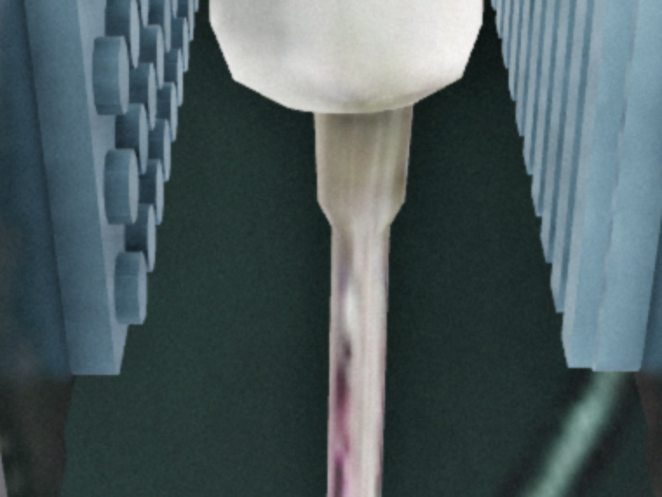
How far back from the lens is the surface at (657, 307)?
The camera is 64 mm from the surface at (657, 307).

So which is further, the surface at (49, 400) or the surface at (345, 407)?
It's the surface at (345, 407).

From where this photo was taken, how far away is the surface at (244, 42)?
It's about 108 mm away.

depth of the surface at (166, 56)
It's roughly 84 mm from the lens.

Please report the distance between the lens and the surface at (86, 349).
The camera is 66 mm from the surface at (86, 349).

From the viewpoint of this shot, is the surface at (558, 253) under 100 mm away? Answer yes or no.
Yes

